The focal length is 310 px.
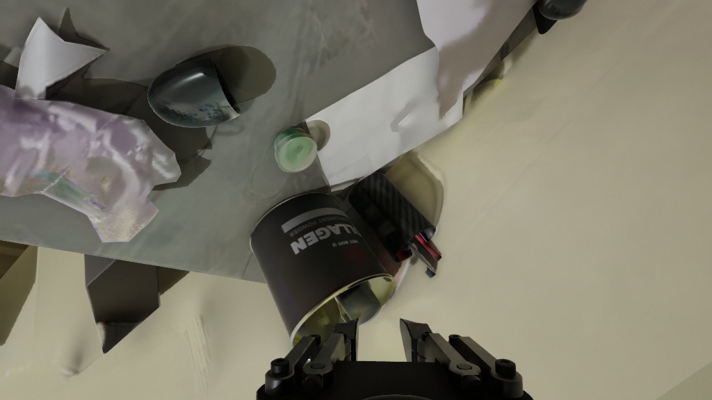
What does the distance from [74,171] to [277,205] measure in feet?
0.632

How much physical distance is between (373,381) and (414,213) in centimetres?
28.9

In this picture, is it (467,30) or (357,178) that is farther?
(357,178)

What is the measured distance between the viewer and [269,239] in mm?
358

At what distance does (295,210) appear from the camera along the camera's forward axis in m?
0.367

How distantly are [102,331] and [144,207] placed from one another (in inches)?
18.29

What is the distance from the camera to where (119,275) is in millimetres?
481

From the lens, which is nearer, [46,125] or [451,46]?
[46,125]

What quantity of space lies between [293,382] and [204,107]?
0.618 feet

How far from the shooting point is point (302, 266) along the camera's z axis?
1.063ft

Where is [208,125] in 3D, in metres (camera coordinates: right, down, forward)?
(-0.110, -0.056, 0.235)

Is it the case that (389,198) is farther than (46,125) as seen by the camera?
Yes

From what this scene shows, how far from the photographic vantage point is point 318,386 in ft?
0.338

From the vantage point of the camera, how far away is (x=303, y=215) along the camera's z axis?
1.185ft

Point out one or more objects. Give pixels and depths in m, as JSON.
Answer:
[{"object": "dark oval shell", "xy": [179, 91], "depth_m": 0.209}]

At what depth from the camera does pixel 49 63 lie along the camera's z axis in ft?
0.600

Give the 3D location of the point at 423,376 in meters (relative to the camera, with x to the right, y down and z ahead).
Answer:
(0.025, 0.066, 0.118)

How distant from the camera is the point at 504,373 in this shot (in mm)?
104
